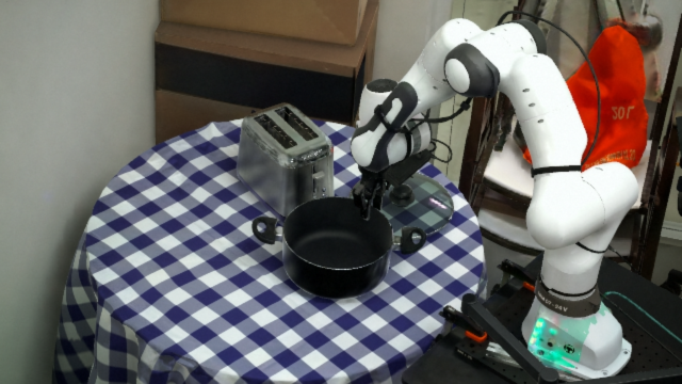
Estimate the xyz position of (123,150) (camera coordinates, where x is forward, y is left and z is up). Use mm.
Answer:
(4331, 566, 107)

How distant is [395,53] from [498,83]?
158.0cm

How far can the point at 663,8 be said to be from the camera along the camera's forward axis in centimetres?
447.1

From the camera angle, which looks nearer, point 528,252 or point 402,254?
point 402,254

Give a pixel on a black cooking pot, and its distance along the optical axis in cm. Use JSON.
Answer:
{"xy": [322, 267], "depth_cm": 357.5}

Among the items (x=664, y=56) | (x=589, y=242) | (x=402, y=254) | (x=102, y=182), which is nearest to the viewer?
(x=589, y=242)

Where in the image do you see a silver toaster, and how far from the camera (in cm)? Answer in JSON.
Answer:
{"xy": [289, 169], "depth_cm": 374.1}

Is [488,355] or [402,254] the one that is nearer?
[488,355]

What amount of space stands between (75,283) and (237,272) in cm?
39.1

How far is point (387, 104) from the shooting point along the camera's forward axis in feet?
11.036

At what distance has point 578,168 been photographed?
3.091 m

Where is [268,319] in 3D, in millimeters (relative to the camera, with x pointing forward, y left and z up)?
(3595, 157, -274)

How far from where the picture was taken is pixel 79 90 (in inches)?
151.85

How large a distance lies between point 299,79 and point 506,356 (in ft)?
4.221

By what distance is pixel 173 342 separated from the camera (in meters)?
3.523

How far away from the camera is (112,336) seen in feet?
11.864

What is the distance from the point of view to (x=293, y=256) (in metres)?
3.613

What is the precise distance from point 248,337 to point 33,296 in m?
0.571

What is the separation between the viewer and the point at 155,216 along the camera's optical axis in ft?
12.583
